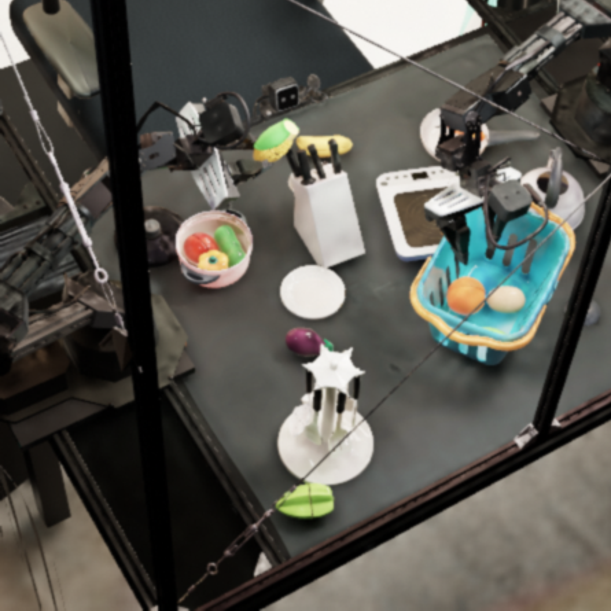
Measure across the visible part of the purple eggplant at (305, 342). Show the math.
True size: about 6.8 cm
Opposite edges: (285, 342), (330, 342)
Apparent size = 330 - 285 = 45 px
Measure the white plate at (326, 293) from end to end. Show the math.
True size: about 10.1 cm
Opposite edges: (280, 291), (345, 291)
Apparent size = 345 - 280 = 65 px
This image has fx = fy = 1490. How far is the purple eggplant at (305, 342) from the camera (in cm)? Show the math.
Distance from the camera = focal length * true size / apparent size = 1490 * 6.8 / 45 = 225.2 cm
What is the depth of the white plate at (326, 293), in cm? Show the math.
Distance from the camera = focal length * true size / apparent size = 1490 * 10.1 / 65 = 231.5 cm
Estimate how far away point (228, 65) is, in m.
2.885
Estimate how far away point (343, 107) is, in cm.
254.6
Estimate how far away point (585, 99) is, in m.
2.487
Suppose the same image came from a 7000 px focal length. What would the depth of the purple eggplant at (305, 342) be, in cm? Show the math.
Distance from the camera = focal length * true size / apparent size = 7000 * 6.8 / 45 = 1057.8 cm
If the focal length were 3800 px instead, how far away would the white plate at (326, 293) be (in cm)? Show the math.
Distance from the camera = focal length * true size / apparent size = 3800 * 10.1 / 65 = 590.5 cm
